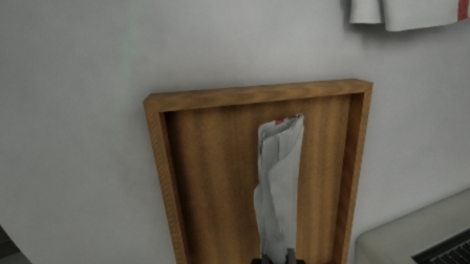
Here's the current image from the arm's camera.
[request] How far ahead of the fingertips is the wooden tray near (x=166, y=184), measured along the gripper's pointing direction? Answer in a sentence.
[reply] The remaining forward travel before the fingers are even with the wooden tray near (x=166, y=184) is 2.5 cm.
[request] Please state the horizontal and vertical adjustment that aligns the gripper's axis with the wooden tray near (x=166, y=184). Answer in a sentence.
[reply] To aim the arm at the wooden tray near (x=166, y=184), jog it 8.0 cm to the left and 4.0 cm up.
